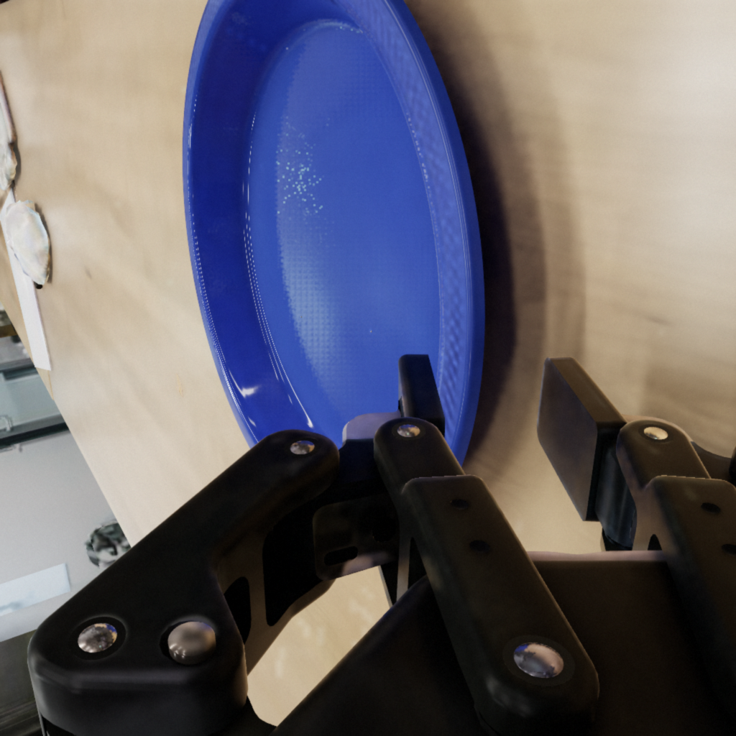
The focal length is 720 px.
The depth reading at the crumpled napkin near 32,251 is 90 centimeters.
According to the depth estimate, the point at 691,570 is 9 centimeters from the camera.
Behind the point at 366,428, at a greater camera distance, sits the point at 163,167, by 31 centimeters.
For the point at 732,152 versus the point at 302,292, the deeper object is the point at 302,292.
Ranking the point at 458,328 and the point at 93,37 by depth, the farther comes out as the point at 93,37.
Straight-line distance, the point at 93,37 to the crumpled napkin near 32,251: 45 centimeters.
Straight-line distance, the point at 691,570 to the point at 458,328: 11 centimeters.
